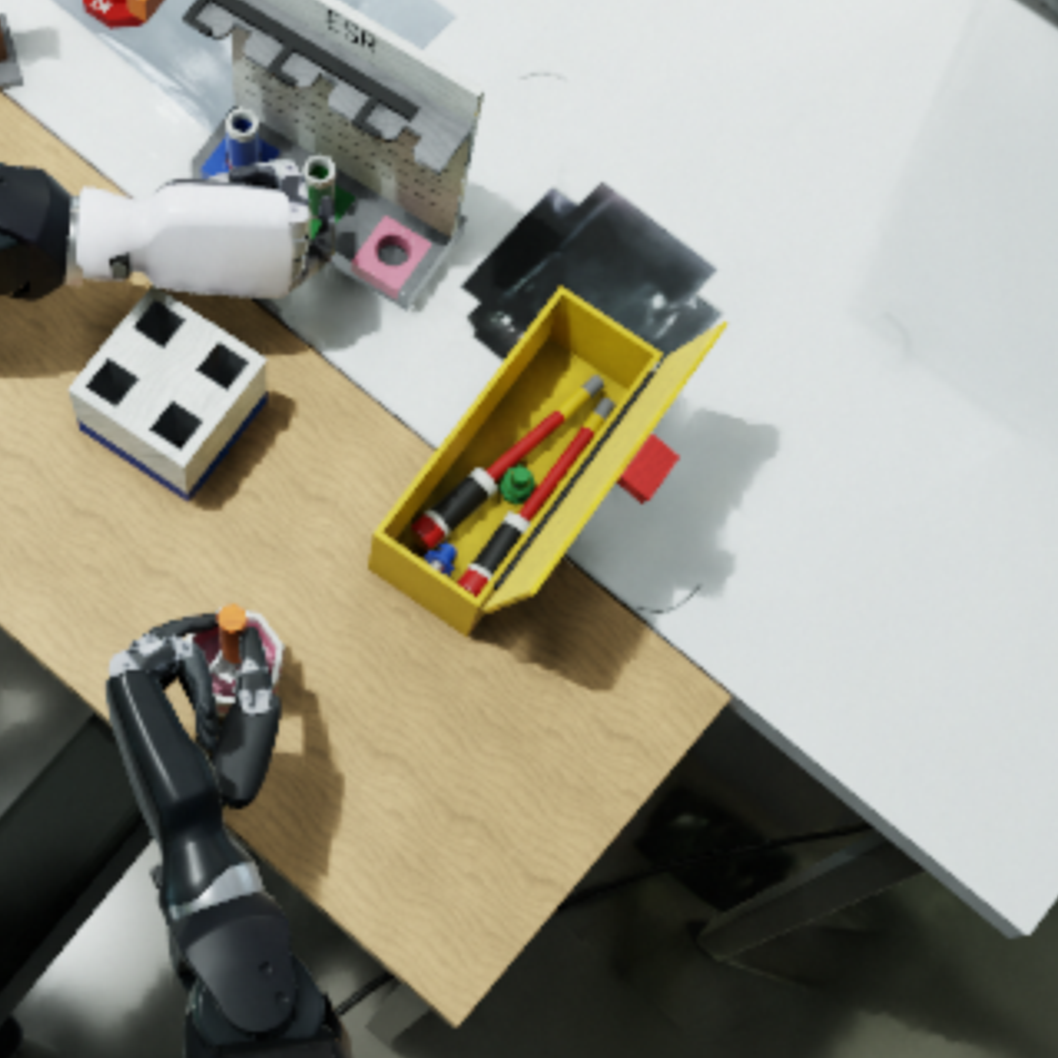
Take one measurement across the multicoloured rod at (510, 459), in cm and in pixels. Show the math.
Real size ≈ 17.4 cm
Edges: (415, 543), (603, 378)
Apparent size = √((603 - 415)² + (543 - 378)²) = 250 px
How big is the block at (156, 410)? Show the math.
Real size ≈ 10.9 cm
Edges: (123, 460), (214, 325)
Apparent size = √((214 - 123)² + (460 - 325)²) = 163 px
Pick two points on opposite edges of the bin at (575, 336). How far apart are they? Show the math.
Real size ≈ 22.5 cm
Edges: (435, 616), (644, 341)
Apparent size = √((644 - 435)² + (616 - 341)²) = 345 px
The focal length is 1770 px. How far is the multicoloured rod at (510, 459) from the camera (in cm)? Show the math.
Distance from the camera = focal length · real size / apparent size = 1770 · 17.4 / 250 = 123.2 cm
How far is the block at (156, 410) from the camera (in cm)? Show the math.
Distance from the camera = focal length · real size / apparent size = 1770 · 10.9 / 163 = 118.4 cm
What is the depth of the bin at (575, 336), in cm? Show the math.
Distance from the camera = focal length · real size / apparent size = 1770 · 22.5 / 345 = 115.4 cm
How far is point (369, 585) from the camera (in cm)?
116.9
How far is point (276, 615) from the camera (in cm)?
115.9
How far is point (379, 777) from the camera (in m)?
1.13
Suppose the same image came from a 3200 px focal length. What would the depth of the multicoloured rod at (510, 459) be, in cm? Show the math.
Distance from the camera = focal length · real size / apparent size = 3200 · 17.4 / 250 = 222.7 cm
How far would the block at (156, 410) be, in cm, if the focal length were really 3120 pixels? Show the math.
Distance from the camera = focal length · real size / apparent size = 3120 · 10.9 / 163 = 208.6 cm
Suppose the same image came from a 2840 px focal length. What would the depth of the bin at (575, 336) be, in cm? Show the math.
Distance from the camera = focal length · real size / apparent size = 2840 · 22.5 / 345 = 185.2 cm
